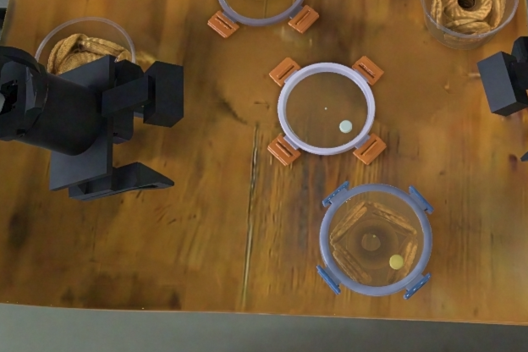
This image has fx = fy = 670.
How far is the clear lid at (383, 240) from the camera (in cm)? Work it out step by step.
Real span ≈ 11.8 cm
Edges: (319, 235), (432, 244)
Apparent span = √((432 − 319)² + (244 − 235)²) = 113 px
Distance = focal length × real span / apparent span = 670 × 11.8 / 113 = 70.0 cm
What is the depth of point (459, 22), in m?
0.80
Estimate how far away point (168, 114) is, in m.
0.49
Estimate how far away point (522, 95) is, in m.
0.50
